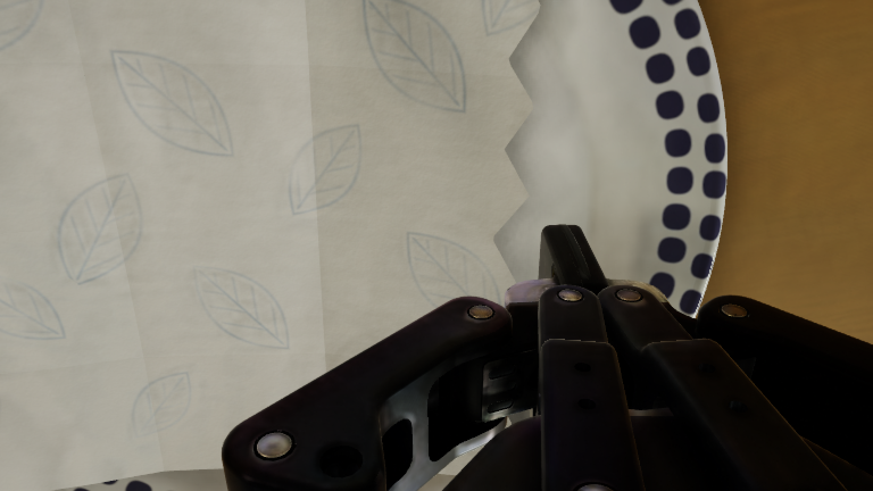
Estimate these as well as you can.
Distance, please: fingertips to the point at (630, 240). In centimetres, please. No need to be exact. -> 4 cm
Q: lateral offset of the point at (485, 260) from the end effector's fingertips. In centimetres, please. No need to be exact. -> left by 2 cm
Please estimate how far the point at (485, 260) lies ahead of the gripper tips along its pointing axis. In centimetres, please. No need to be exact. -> 2 cm
